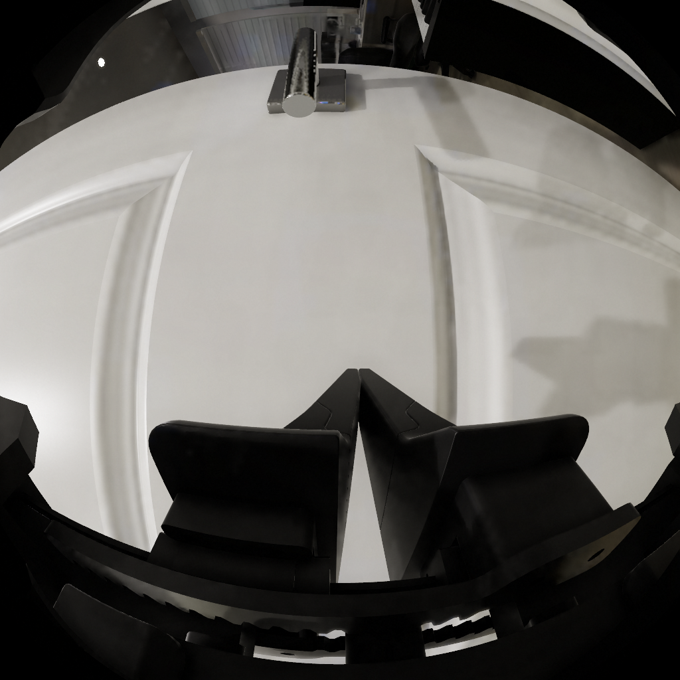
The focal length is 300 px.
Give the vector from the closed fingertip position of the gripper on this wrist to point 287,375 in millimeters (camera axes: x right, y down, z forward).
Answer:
(-35, 4, 50)

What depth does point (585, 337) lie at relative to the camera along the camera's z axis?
0.170 meters

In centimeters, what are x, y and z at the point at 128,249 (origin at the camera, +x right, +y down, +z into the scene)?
(-15.8, -6.8, 17.5)

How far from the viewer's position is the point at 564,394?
0.164 metres

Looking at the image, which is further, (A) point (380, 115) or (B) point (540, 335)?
(A) point (380, 115)

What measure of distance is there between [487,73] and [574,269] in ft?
1.912

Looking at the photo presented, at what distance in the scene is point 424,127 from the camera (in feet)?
0.624

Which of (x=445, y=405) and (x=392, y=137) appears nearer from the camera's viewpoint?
(x=445, y=405)

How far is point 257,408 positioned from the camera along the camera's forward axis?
0.158 metres

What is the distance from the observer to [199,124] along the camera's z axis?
188 mm

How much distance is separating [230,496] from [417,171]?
0.707 ft

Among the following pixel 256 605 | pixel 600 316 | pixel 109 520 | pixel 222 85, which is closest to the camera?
pixel 256 605

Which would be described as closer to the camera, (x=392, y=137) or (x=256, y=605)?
(x=256, y=605)

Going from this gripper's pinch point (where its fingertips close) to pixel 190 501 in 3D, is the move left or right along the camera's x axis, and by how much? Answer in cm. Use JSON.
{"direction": "left", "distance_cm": 3.0}

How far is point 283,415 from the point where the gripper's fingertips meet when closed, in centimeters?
6.5

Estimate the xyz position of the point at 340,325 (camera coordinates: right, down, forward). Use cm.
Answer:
(0.1, -0.8, 16.5)

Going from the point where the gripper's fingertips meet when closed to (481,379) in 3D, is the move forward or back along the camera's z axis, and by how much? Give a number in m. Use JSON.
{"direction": "forward", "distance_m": 0.057}

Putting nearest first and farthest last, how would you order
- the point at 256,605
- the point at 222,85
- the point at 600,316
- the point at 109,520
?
the point at 256,605
the point at 109,520
the point at 600,316
the point at 222,85

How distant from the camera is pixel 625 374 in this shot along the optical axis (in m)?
0.167

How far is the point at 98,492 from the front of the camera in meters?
0.145

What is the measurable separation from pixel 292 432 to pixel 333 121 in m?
0.239

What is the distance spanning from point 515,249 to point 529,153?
116 mm

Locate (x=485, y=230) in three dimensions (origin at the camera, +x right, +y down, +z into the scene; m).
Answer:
(0.101, -0.076, 0.179)

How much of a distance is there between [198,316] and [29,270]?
8.80 inches

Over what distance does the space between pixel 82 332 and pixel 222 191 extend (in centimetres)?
14.8

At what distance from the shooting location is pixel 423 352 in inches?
6.47

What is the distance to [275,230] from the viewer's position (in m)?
0.173
